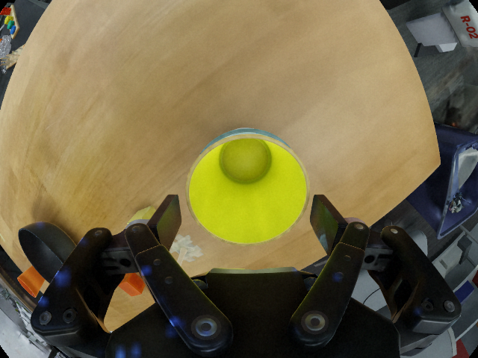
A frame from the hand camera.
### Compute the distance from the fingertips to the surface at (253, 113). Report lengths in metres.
Around 0.104 m to the surface at (253, 113).

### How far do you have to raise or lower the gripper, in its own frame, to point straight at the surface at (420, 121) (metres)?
0.070 m up relative to the gripper axis.

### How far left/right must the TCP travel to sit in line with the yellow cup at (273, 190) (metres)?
0.025 m to the right or so.

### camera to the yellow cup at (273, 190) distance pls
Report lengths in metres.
It's roughly 0.171 m from the lens.

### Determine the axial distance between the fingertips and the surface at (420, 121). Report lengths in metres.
Looks like 0.086 m.

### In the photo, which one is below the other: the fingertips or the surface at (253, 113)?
In the photo, the fingertips are below the surface at (253, 113).

